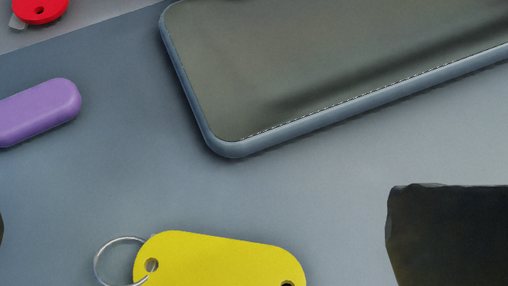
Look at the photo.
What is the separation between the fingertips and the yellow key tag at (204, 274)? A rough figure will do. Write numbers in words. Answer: six centimetres
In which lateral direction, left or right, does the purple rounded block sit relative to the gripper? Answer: left
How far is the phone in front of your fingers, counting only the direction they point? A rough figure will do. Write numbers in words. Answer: ten centimetres
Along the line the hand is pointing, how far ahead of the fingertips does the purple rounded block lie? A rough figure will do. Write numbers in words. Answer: seven centimetres
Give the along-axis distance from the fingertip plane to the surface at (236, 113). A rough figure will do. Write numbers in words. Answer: seven centimetres
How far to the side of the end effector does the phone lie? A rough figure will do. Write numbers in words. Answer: six centimetres right
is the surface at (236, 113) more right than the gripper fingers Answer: yes
